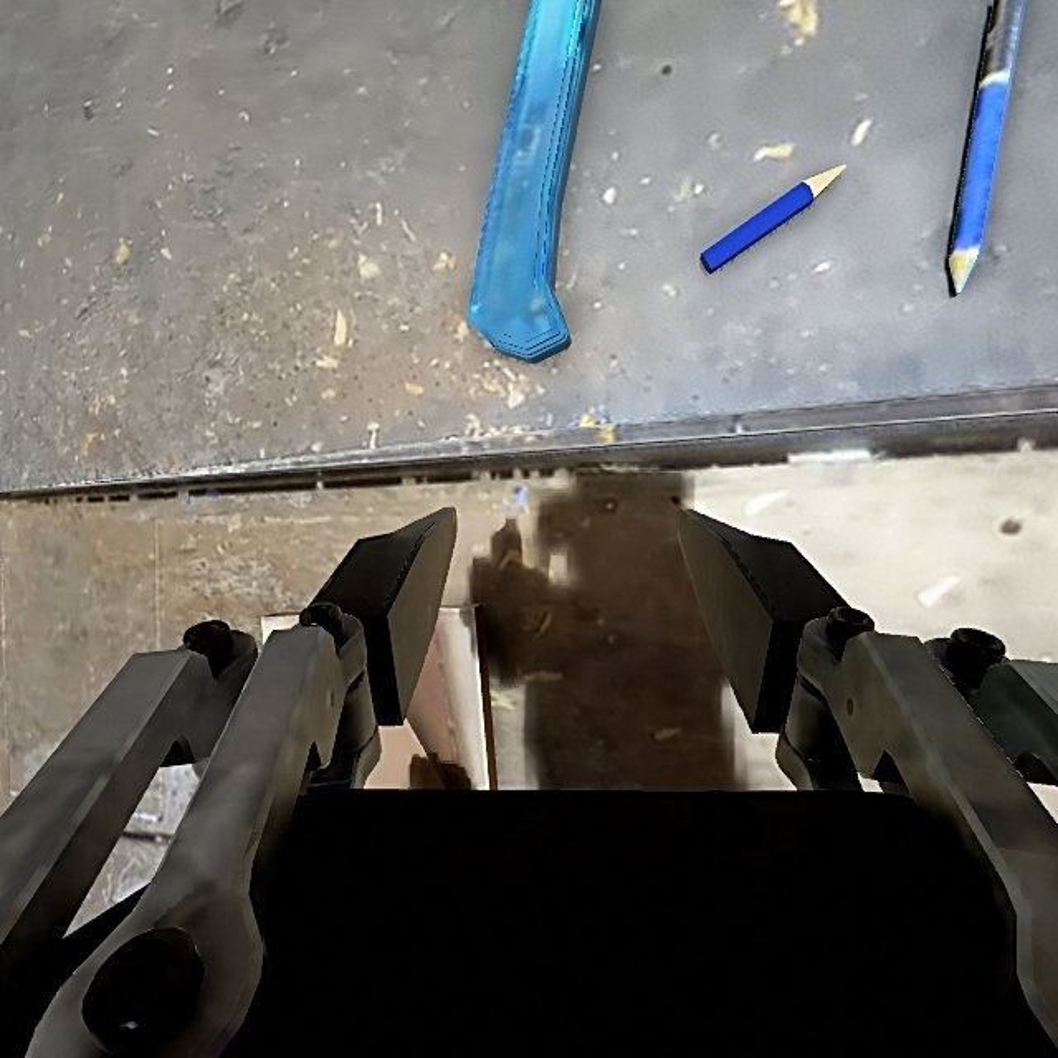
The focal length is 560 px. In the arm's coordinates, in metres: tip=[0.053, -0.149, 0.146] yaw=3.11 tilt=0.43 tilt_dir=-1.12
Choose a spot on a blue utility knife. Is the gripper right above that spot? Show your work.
Blue utility knife: at (528, 278)
Where the gripper would land: (605, 514)
Offset right in the picture ≈ -0.027 m
Offset up in the picture ≈ 0.086 m
Picture right, in the arm's axes = (cos(yaw), sin(yaw)) = (cos(3.11), sin(3.11)) = (-1.000, 0.032)
Picture up, in the arm's axes = (-sin(yaw), cos(yaw)) = (-0.032, -1.000)
Move = offset right × picture right + offset up × picture up = -0.027 × (-1.000, 0.032) + 0.086 × (-0.032, -1.000) = (0.024, -0.087) m
Target = tip + move = (0.053, -0.149) + (0.024, -0.087) = (0.077, -0.236) m
Length of the move = √(0.024² + (-0.087)²) = 0.090 m
Lined up (within 0.02 m)? 0.090 ≥ 0.02, so no
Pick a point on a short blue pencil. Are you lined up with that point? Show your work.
Short blue pencil: at (807, 197)
Where the gripper would land: (605, 514)
Offset right in the picture ≈ 0.068 m
Offset up in the picture ≈ 0.107 m
Picture right, in the arm's axes = (cos(yaw), sin(yaw)) = (cos(3.11), sin(3.11)) = (-1.000, 0.032)
Picture up, in the arm's axes = (-sin(yaw), cos(yaw)) = (-0.032, -1.000)
Move = offset right × picture right + offset up × picture up = 0.068 × (-1.000, 0.032) + 0.107 × (-0.032, -1.000) = (-0.071, -0.105) m
Target = tip + move = (0.053, -0.149) + (-0.071, -0.105) = (-0.018, -0.254) m
Length of the move = √((-0.071)² + (-0.105)²) = 0.127 m
Lined up (within 0.02 m)? 0.127 ≥ 0.02, so no
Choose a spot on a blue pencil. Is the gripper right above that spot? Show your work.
Blue pencil: at (986, 113)
Where the gripper would land: (605, 514)
Offset right in the picture ≈ 0.118 m
Offset up in the picture ≈ 0.126 m
Picture right, in the arm's axes = (cos(yaw), sin(yaw)) = (cos(3.11), sin(3.11)) = (-1.000, 0.032)
Picture up, in the arm's axes = (-sin(yaw), cos(yaw)) = (-0.032, -1.000)
Move = offset right × picture right + offset up × picture up = 0.118 × (-1.000, 0.032) + 0.126 × (-0.032, -1.000) = (-0.122, -0.122) m
Target = tip + move = (0.053, -0.149) + (-0.122, -0.122) = (-0.069, -0.271) m
Length of the move = √((-0.122)² + (-0.122)²) = 0.173 m
Lined up (within 0.02 m)? 0.173 ≥ 0.02, so no
